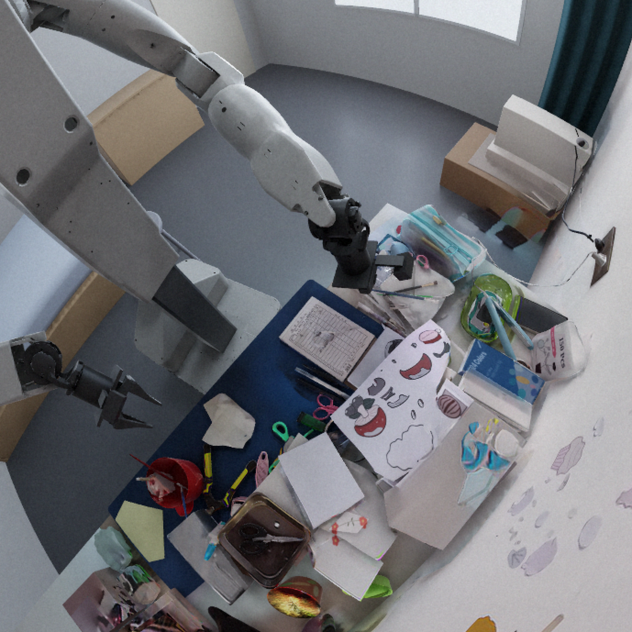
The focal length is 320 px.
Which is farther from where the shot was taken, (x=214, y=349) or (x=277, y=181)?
(x=214, y=349)

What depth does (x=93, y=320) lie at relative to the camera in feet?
5.517

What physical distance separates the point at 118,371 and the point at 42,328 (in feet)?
5.342

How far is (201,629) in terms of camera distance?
16.00 inches

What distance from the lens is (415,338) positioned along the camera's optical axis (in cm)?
61.1

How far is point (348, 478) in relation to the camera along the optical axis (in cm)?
51.7

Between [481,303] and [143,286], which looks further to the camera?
[143,286]

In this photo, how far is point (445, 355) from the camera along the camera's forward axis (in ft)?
1.891

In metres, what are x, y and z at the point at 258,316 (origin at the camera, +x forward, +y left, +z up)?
(1.311, 0.242, -0.004)

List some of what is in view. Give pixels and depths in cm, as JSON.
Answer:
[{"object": "dark brown tray", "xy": [252, 512], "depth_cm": 51.7}, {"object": "paper notepad", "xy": [309, 330], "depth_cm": 70.3}, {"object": "white character sheet", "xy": [385, 398], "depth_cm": 56.4}]

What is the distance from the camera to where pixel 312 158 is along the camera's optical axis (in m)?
0.422

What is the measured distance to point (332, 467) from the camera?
20.98 inches

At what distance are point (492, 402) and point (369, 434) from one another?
0.833ft

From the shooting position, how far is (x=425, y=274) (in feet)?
2.230

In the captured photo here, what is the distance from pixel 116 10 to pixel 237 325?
118.1 centimetres

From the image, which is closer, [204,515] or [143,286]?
[204,515]

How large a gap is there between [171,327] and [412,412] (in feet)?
3.238

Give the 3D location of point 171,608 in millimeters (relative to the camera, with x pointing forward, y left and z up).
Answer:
(427, 304, -641)
